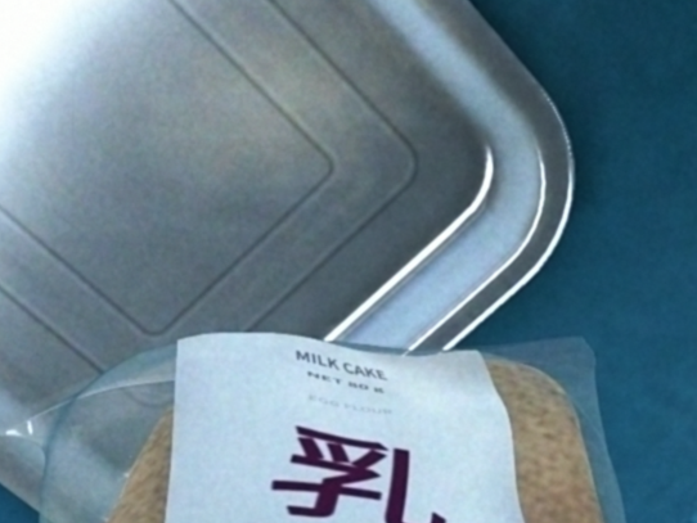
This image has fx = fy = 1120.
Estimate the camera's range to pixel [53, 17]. 0.296 m
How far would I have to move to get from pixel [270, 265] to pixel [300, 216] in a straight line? 0.017 m
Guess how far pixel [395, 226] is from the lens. 0.325 m
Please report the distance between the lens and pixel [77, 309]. 0.325 m
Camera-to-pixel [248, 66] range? 0.305 m
